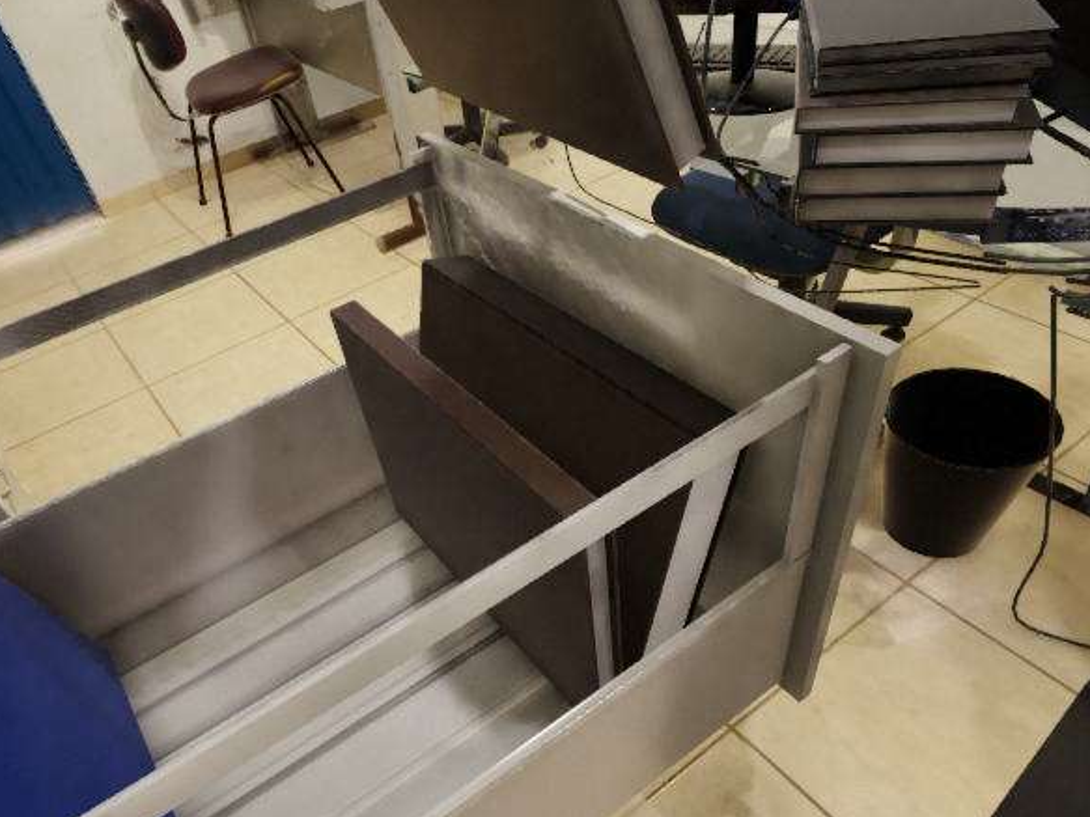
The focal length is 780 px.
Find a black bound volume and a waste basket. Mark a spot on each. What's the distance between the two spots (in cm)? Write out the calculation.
Black bound volume: at (909, 68), depth ≈ 78.2 cm
Waste basket: at (930, 441), depth ≈ 154.7 cm
Gap across the image ≈ 50.6 cm
Depth gap = 154.7 − 78.2 = 76.5 cm
Distance = √(gap across the image² + depth gap²) = √(50.6² + 76.5²) = 91.7 cm
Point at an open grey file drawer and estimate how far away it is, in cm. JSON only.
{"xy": [385, 782], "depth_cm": 54.7}
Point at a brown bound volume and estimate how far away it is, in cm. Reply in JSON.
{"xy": [456, 480], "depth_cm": 52.9}
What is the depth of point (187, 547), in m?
0.68
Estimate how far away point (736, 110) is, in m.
1.17
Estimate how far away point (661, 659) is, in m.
0.43
